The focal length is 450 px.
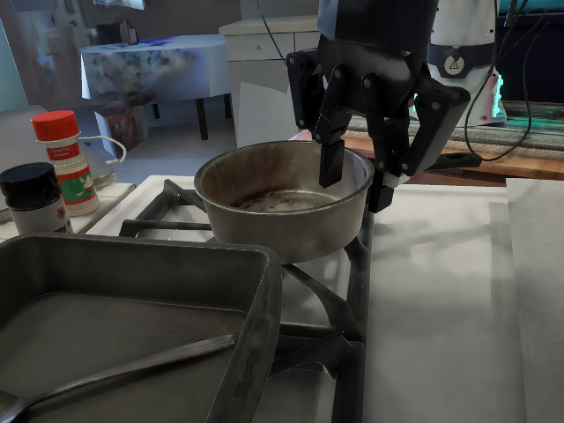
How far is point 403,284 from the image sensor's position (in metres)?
0.392

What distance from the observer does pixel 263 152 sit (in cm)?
47.8

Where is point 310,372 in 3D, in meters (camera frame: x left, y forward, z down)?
(-0.022, 0.348, 0.124)

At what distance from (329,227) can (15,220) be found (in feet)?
0.877

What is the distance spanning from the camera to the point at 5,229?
1.661 ft

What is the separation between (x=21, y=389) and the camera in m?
0.275

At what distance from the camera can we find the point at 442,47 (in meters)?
0.795

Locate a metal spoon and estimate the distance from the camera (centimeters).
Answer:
(16, 406), 25.6 centimeters

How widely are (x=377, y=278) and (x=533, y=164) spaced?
0.503 metres

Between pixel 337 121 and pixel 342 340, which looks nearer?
pixel 342 340

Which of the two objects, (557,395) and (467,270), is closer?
(557,395)

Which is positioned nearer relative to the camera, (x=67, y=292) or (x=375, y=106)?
(x=375, y=106)

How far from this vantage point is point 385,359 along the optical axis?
319 mm

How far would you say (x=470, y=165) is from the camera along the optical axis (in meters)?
0.424

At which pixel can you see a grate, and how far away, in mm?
(347, 374), 297 mm

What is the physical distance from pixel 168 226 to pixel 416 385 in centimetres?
27.2

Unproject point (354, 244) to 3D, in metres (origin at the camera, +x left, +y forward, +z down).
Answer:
(-0.067, 0.417, 0.031)

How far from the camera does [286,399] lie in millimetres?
328

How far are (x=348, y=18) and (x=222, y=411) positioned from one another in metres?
0.222
